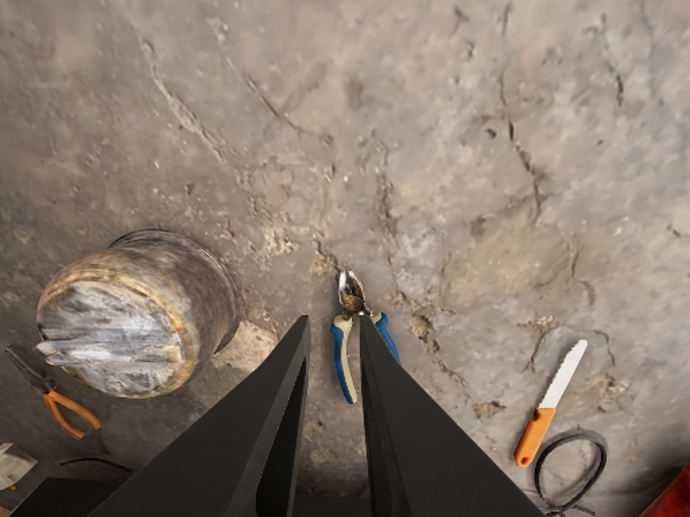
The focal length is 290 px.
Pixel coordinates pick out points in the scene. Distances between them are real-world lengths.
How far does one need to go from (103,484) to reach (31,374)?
16.9cm

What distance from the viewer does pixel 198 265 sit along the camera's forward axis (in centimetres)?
28.7

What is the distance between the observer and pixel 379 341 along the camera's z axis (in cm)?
8.5

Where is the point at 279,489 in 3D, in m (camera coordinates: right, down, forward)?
(-0.018, 0.064, 0.078)

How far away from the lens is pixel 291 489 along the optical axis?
81 millimetres

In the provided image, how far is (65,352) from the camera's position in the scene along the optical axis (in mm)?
248

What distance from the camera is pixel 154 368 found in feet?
0.845

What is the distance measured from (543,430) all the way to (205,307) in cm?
43.1

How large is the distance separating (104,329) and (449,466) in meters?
0.301

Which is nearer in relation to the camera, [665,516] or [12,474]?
[665,516]

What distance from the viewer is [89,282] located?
23.1 centimetres

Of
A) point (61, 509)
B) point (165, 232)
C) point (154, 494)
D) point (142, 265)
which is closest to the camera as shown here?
point (154, 494)

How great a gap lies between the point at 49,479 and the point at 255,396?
552 millimetres

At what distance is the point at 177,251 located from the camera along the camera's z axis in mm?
284

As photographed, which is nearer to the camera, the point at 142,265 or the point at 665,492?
the point at 142,265

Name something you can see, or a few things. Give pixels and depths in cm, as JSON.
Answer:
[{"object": "orange-handled needle-nose pliers", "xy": [31, 372], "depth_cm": 36.1}, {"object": "black cord", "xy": [555, 510], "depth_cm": 40.1}, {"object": "orange handled knife", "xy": [537, 431], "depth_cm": 36.5}, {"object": "weathered metal pot", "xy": [74, 299], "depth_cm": 23.6}]

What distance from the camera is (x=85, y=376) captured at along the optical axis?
0.263 m

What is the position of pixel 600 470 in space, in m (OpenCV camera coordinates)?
(0.345, 0.287, 0.385)
